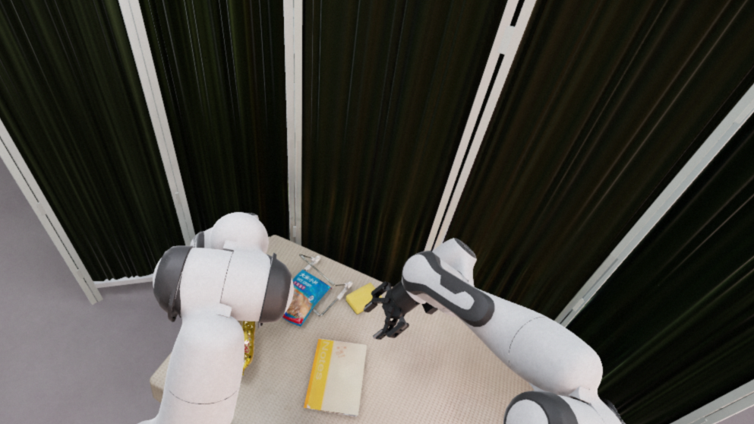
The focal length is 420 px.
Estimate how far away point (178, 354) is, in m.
0.588
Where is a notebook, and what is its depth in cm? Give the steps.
Pixel: (347, 371)
Opposite edges: (330, 412), (342, 341)
Apparent size = √((342 - 330)² + (412 - 341)²) = 72 px
Real size ≈ 20.9 cm
Distance = focal length · real size / apparent size = 420 · 20.9 / 72 = 121.9 cm
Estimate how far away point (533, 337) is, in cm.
65.7
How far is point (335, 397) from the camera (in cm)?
115.6
